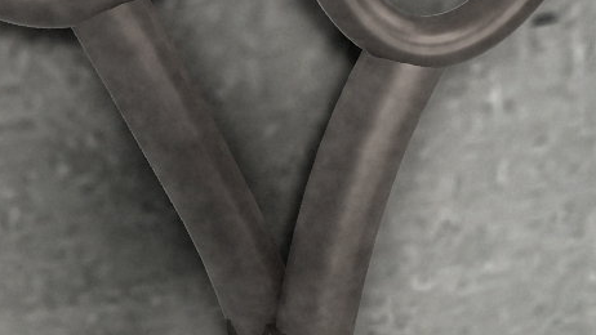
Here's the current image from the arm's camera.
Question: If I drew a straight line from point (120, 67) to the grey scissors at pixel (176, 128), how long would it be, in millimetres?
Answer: 10 mm.

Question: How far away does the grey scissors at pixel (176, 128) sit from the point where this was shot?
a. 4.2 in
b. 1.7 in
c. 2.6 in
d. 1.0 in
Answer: a

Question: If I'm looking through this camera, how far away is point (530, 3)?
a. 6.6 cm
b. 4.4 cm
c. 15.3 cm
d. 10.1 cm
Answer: d

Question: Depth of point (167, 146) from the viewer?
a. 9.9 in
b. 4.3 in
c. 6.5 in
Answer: b

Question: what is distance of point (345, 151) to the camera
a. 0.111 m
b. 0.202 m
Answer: a

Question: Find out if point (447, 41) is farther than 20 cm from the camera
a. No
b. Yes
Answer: a

